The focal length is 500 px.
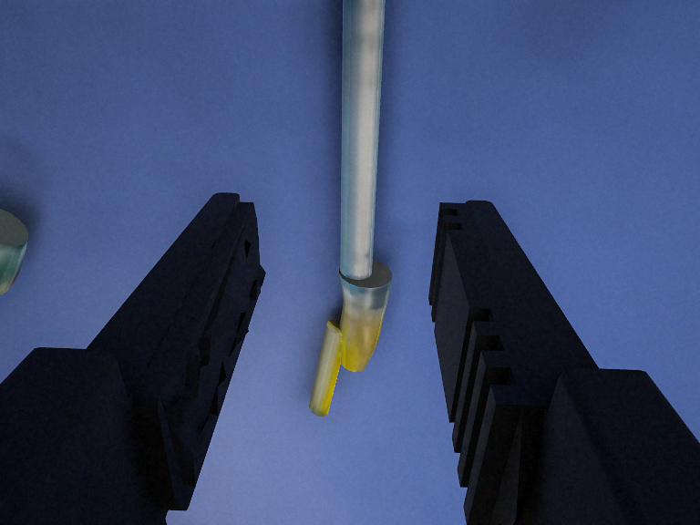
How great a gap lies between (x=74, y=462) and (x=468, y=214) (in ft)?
0.17

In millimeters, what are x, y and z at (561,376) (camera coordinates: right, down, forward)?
(15, 8, 35)

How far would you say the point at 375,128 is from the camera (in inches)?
3.34

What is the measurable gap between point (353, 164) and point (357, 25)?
2.2 centimetres

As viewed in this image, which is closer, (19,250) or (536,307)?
(536,307)

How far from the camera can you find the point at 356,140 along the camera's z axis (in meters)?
0.09

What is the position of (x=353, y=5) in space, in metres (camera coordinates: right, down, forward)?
(0.000, -0.039, 0.075)

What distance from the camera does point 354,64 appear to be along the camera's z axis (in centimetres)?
7.9

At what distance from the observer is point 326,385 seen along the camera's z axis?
4.58 inches

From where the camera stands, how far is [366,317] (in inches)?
4.03

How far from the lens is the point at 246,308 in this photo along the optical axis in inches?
2.56

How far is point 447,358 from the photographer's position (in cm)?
5.8

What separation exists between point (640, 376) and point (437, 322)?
34mm

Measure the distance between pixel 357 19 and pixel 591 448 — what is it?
0.07m

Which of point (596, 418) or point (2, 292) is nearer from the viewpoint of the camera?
point (596, 418)

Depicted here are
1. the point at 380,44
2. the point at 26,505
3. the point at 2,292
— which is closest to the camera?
the point at 26,505

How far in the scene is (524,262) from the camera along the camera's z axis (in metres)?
0.06
